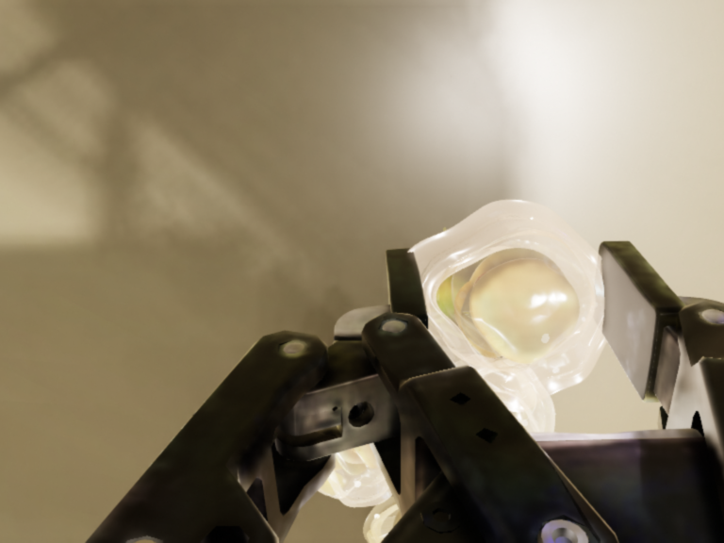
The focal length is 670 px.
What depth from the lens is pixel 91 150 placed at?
0.23 meters

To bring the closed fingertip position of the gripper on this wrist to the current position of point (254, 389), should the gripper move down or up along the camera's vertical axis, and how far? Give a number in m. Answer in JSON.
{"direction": "down", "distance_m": 0.018}

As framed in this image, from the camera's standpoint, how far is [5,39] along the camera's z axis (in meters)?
0.22

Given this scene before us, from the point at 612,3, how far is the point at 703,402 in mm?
188

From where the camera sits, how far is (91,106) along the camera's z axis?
0.22 m

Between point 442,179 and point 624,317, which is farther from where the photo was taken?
point 442,179

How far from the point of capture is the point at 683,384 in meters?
0.12

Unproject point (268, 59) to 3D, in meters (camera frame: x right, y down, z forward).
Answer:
(-0.032, -0.072, 0.229)

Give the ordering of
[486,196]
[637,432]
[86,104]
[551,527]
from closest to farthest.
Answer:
[551,527] < [637,432] < [86,104] < [486,196]

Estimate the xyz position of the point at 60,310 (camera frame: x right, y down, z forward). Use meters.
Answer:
(-0.104, 0.013, 0.231)

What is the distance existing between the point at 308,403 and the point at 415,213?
13.5 centimetres

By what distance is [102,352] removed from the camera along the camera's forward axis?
0.23 meters

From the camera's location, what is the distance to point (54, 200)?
0.23m

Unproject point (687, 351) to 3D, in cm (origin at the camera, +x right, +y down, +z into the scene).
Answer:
(5.6, 1.4, 11.6)

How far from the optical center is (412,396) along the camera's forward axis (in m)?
0.10

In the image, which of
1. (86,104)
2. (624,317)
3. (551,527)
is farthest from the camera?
(86,104)

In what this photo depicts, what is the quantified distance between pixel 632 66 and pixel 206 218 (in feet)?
0.54

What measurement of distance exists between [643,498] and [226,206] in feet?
0.58

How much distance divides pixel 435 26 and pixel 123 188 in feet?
0.40

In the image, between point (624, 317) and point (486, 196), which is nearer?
point (624, 317)

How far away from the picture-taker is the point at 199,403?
0.794 ft

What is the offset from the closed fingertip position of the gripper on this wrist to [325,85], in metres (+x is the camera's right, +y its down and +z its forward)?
(-0.049, -0.066, 0.060)

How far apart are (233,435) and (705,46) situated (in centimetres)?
23.6

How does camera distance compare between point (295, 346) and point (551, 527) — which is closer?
point (551, 527)

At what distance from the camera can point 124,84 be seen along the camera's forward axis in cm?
22.4

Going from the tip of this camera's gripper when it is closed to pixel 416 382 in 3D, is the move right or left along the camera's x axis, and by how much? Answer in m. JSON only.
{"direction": "left", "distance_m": 0.028}

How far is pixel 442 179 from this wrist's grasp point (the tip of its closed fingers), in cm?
7.9
